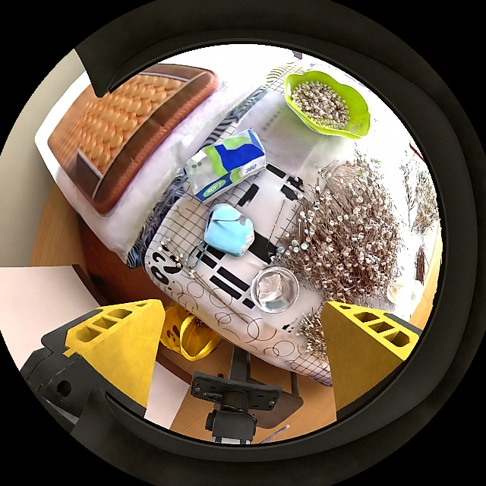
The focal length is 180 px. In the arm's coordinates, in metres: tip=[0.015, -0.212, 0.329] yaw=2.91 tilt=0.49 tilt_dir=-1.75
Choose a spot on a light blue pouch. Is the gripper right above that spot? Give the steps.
Light blue pouch: pixel (226, 224)
Going straight down, the gripper lands at: (246, 270)
Gap right in the image ≈ -0.035 m
Gap up in the image ≈ 0.085 m
Image right, in the arm's axes = (cos(yaw), sin(yaw)) = (cos(2.91), sin(2.91)) = (-0.973, 0.230)
Image up, in the arm's axes = (-sin(yaw), cos(yaw)) = (-0.230, -0.973)
Move = gap right × image right + gap up × image up = -0.035 × (-0.973, 0.230) + 0.085 × (-0.230, -0.973) = (0.015, -0.091) m
Goal = tip + move = (0.015, -0.212) + (0.015, -0.091) = (0.030, -0.303) m
Length of the move = √(0.015² + (-0.091)²) = 0.092 m
Lined up (within 0.02 m)? 0.092 ≥ 0.02, so no
